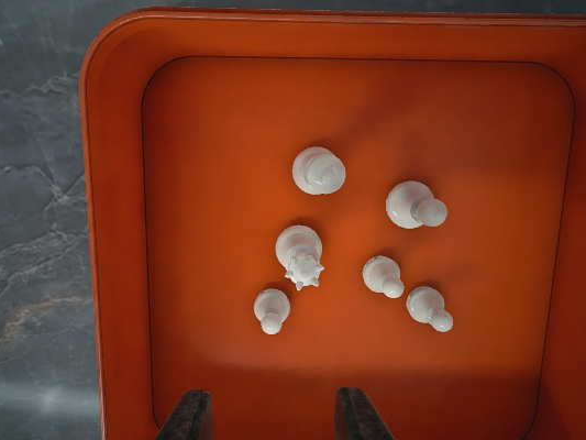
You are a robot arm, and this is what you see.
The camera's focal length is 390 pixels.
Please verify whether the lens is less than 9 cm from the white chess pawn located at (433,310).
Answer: no
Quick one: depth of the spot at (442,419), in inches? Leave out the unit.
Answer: 7.5
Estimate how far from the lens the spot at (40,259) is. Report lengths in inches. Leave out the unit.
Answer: 6.9
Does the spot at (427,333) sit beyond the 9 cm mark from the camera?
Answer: yes
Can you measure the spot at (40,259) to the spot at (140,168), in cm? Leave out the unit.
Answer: 6.6
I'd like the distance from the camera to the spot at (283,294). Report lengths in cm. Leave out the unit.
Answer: 17.3
